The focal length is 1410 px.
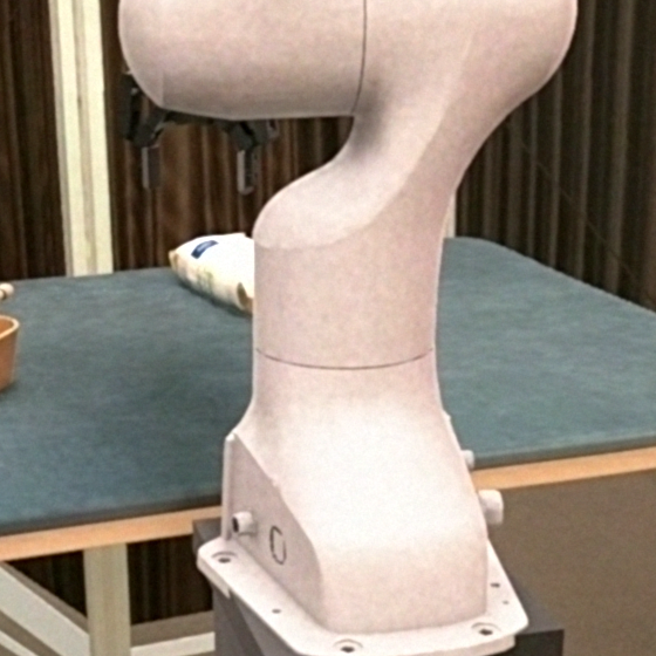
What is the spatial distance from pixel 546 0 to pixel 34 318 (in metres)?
0.852

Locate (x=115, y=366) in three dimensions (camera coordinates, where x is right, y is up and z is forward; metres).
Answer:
(-0.203, -0.036, 1.337)

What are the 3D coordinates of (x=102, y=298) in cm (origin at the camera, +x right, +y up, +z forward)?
(-25.5, 3.4, 158.2)

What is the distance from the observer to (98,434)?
1.157 m

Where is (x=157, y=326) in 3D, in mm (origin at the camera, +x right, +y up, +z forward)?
(-178, 2, 1470)

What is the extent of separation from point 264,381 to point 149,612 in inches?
44.03

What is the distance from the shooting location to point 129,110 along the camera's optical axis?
1265 mm

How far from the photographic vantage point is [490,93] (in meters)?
0.798

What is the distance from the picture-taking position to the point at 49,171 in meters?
1.730

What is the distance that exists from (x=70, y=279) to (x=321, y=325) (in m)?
0.913

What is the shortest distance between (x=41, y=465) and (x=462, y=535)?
419 mm

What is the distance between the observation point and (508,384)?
128.5 centimetres

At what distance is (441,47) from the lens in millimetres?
777

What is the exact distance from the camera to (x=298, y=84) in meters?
0.779

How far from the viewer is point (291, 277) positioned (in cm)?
81.3

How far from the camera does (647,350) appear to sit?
1.385m
